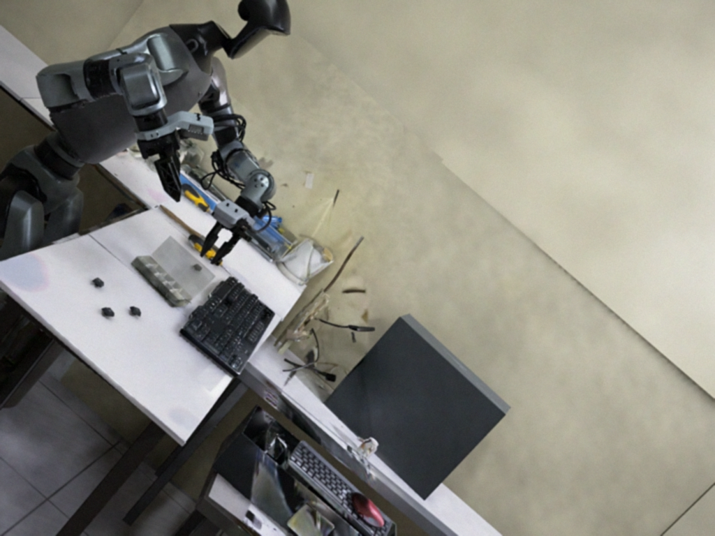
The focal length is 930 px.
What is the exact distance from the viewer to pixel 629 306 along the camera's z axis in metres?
2.43

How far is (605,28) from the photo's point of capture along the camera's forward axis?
92.25 inches

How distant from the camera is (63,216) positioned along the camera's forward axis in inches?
74.46

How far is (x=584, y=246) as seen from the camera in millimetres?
2424

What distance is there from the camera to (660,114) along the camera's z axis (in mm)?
2352

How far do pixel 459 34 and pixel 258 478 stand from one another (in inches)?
48.13

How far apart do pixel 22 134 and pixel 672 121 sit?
1.76 metres

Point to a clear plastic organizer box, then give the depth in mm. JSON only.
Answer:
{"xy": [186, 271], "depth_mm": 1815}

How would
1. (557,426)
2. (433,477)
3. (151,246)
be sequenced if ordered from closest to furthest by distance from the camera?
(151,246), (433,477), (557,426)

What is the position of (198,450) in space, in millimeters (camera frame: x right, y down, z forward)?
(-456, 524, 2662)

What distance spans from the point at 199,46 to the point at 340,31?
2.662ft

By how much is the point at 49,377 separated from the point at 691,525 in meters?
1.83

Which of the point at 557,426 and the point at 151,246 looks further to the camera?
the point at 557,426

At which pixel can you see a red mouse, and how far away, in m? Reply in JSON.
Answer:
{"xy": [368, 514], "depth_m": 2.127}

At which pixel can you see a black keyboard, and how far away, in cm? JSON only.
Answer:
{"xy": [230, 317], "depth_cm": 186.4}

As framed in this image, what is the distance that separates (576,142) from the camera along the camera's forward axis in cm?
239.1

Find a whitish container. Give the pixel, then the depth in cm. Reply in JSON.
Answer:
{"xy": [299, 266], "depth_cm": 245.1}

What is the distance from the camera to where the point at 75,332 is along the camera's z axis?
1.41 meters

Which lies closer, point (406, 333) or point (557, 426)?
point (406, 333)

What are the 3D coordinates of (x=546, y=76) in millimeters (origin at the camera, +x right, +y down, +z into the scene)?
(485, -492, 2380)

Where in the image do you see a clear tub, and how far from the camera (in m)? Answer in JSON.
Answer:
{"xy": [271, 236], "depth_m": 2.436}

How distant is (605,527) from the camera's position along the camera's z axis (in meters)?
2.53
